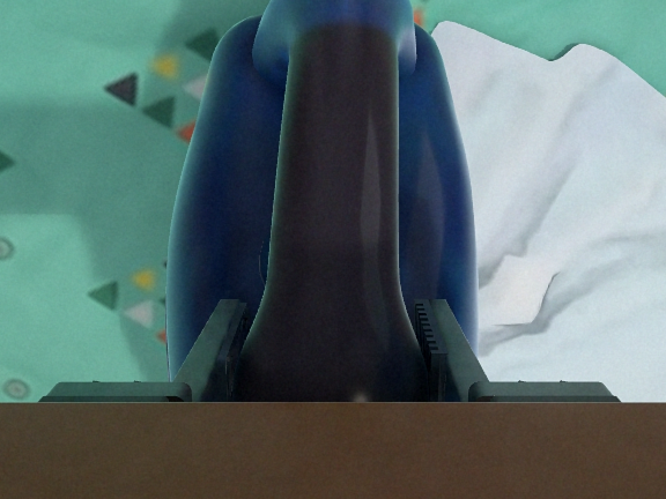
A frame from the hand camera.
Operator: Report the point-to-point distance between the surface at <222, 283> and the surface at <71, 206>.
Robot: Around 21 centimetres, point to point.
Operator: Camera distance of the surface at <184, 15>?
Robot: Depth: 37 centimetres.
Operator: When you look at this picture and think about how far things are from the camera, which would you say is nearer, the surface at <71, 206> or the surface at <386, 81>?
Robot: The surface at <386, 81> is nearer the lens.
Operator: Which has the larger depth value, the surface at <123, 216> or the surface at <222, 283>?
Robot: The surface at <123, 216> is the farther one.
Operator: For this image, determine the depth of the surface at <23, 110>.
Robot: 38 centimetres.
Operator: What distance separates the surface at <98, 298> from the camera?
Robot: About 42 centimetres from the camera.
